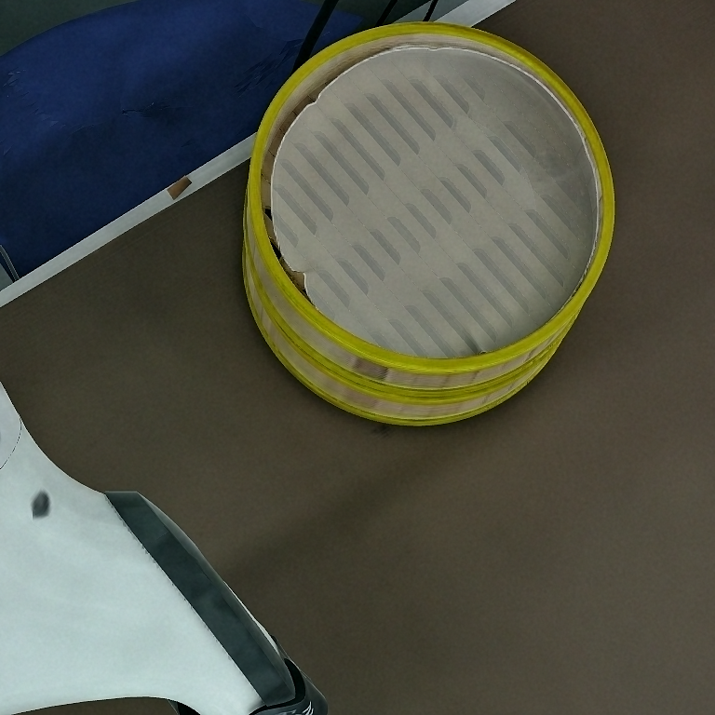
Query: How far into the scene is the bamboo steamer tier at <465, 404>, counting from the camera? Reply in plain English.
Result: Looking through the camera, the bamboo steamer tier at <465, 404> is about 114.1cm away.
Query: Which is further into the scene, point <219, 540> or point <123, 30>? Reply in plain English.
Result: Ranking point <219, 540> and point <123, 30> by depth, the farther comes out as point <123, 30>.
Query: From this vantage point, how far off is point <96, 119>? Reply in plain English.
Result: Relative to the camera, point <96, 119> sits at a depth of 198.9cm.
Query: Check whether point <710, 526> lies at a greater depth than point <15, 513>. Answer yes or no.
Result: yes
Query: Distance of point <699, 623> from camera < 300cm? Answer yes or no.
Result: yes
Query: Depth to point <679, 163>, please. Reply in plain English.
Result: The picture puts point <679, 163> at a depth of 124.3cm.
